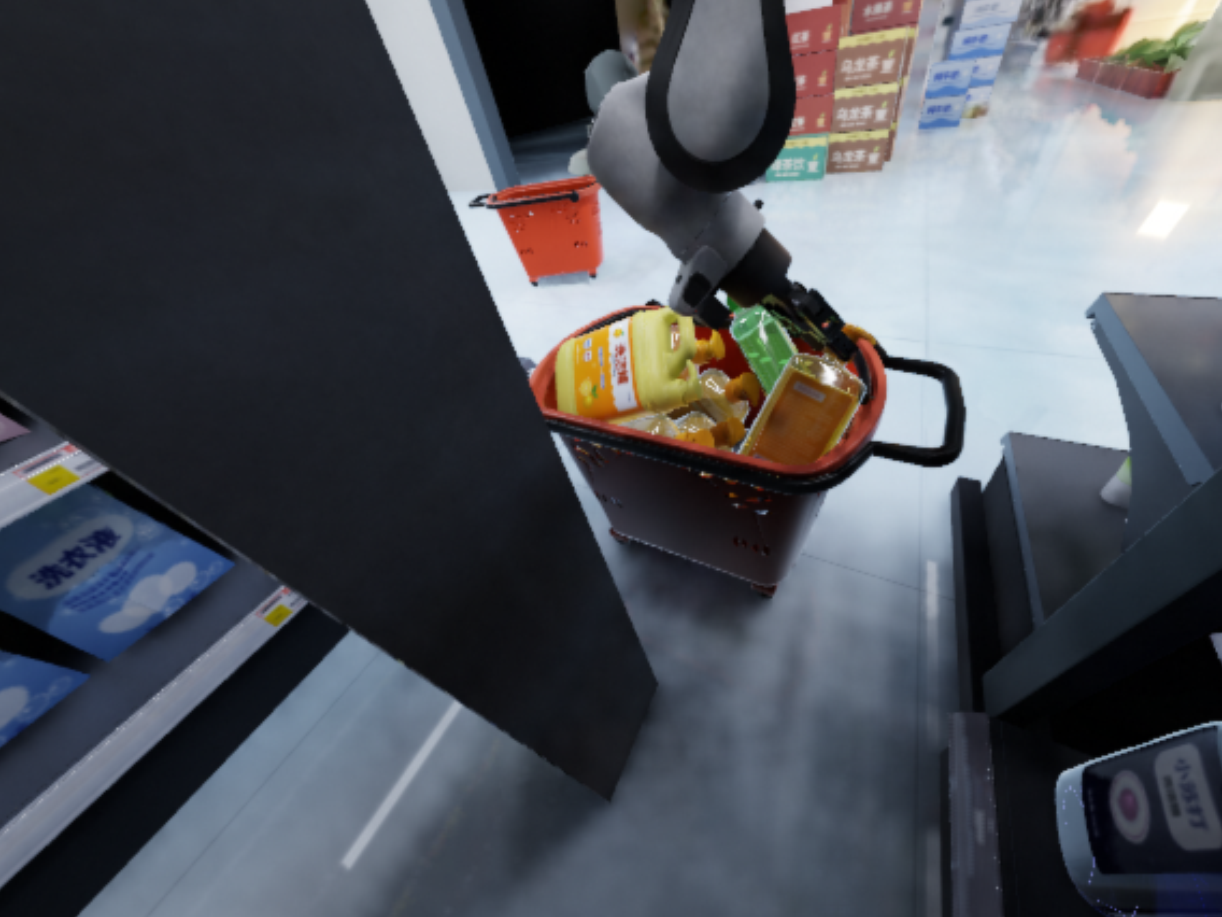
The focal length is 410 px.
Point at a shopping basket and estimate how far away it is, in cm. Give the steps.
Position in the image: (549, 246)
Endpoints: (532, 182), (547, 275)
Span in pixels = √((547 − 532)² + (275 − 182)²) = 94 px
Physical span ≈ 43.2 cm
Distance = focal length × physical span / span in pixels = 410 × 43.2 / 94 = 188.4 cm
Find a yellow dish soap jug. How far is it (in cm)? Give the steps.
Position in the image: (597, 369)
Endpoints: (616, 323), (636, 419)
Span in pixels = √((636 − 616)² + (419 − 323)²) = 98 px
Physical span ≈ 13.9 cm
Distance = focal length × physical span / span in pixels = 410 × 13.9 / 98 = 58.2 cm
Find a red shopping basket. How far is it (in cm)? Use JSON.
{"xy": [678, 524], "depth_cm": 62.7}
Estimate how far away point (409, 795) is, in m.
0.544
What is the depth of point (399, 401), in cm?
18.0
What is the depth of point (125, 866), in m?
0.525
